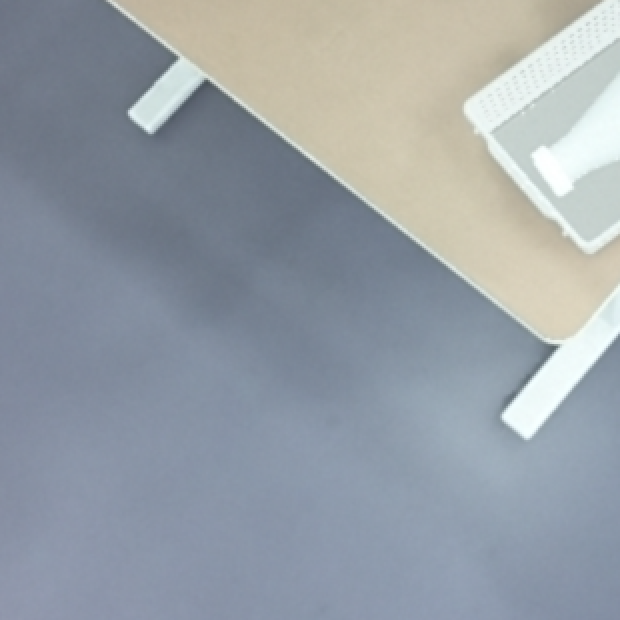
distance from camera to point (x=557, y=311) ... 1.41m
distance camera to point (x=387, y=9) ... 1.56m
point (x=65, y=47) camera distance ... 2.67m
